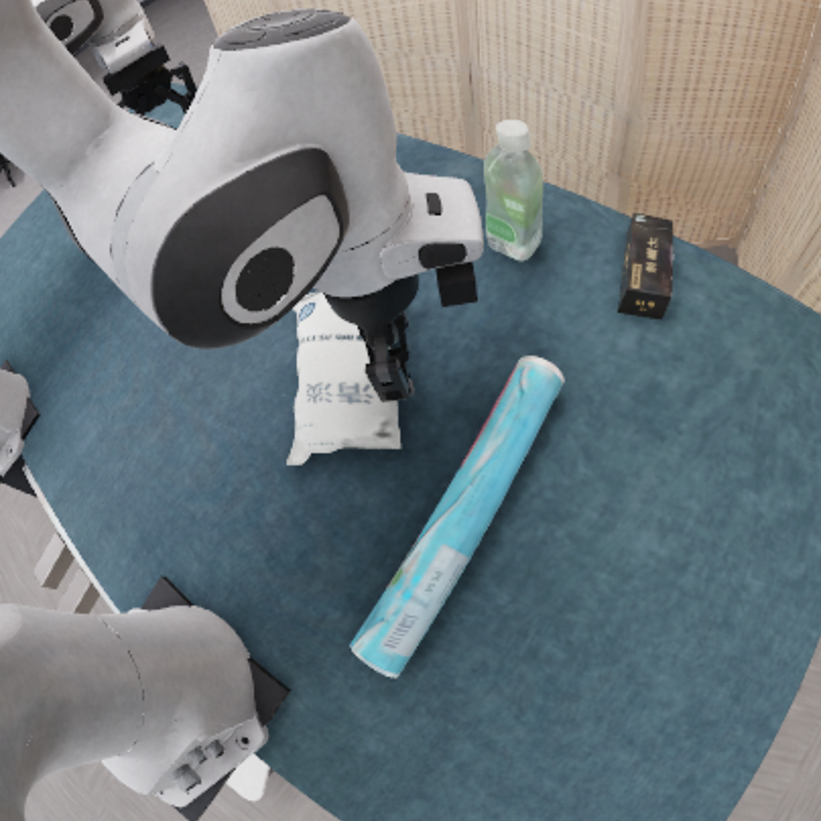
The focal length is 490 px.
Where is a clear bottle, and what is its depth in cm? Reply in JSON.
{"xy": [517, 232], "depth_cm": 50.0}
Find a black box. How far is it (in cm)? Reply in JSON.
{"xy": [657, 240], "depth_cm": 49.1}
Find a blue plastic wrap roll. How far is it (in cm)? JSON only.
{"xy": [391, 620], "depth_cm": 32.9}
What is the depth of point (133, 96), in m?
0.527
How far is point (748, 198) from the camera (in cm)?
123.9
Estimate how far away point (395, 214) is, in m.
0.281
